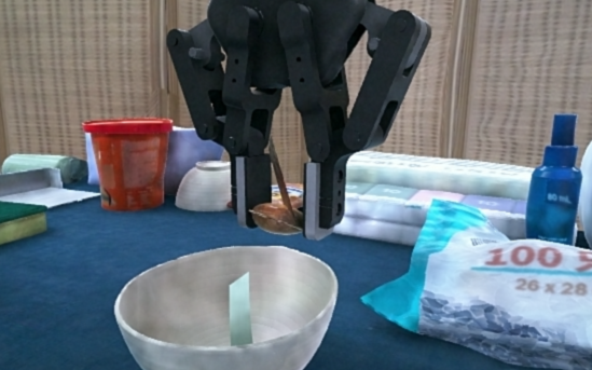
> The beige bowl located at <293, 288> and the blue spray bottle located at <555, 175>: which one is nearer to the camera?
beige bowl
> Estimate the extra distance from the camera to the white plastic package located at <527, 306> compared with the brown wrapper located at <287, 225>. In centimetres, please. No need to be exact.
7
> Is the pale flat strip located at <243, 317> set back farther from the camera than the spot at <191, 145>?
No.
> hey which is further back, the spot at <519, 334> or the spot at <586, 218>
spot at <586, 218>
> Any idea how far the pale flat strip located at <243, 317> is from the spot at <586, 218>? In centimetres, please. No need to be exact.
37
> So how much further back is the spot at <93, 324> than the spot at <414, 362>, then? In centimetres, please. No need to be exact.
5
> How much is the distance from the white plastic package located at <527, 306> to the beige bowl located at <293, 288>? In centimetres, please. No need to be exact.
15
